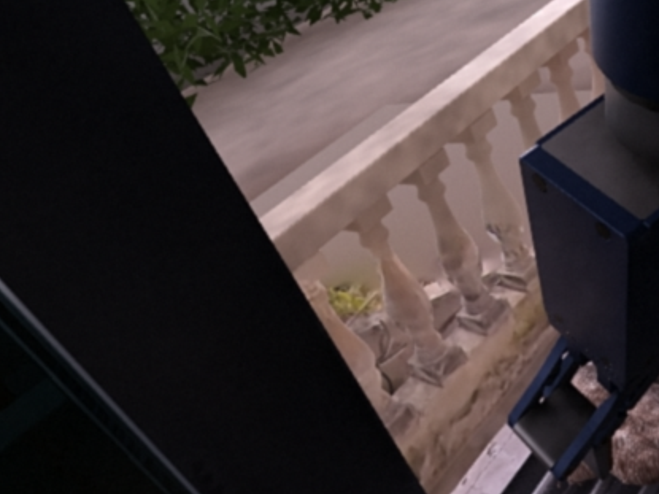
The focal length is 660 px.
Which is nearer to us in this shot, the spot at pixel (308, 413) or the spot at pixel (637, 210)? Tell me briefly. The spot at pixel (637, 210) sits closer.
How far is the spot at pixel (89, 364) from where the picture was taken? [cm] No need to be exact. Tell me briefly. Its depth is about 16 cm.
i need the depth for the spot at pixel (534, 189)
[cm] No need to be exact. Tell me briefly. Roughly 17 cm from the viewpoint.
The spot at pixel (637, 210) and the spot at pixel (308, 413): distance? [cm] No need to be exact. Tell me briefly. Roughly 11 cm.
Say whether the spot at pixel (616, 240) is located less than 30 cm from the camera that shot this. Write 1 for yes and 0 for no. 1
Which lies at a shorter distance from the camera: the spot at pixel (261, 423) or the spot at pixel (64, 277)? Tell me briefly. I'd say the spot at pixel (64, 277).
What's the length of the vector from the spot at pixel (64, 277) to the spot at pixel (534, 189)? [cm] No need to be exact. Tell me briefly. About 11 cm apart.
